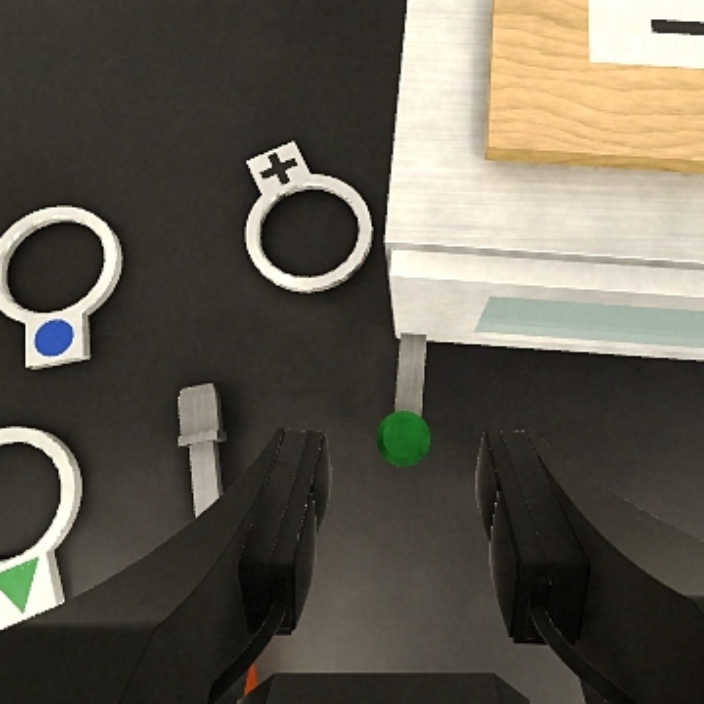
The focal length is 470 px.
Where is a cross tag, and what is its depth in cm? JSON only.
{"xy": [274, 165], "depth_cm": 23.8}
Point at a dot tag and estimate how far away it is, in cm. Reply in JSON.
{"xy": [67, 335], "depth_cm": 21.7}
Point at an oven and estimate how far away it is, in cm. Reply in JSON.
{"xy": [489, 237], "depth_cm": 12.8}
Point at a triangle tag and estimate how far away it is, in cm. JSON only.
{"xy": [18, 583], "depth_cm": 19.2}
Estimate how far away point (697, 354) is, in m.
0.181
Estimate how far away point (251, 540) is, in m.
0.085
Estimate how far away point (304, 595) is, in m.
0.088
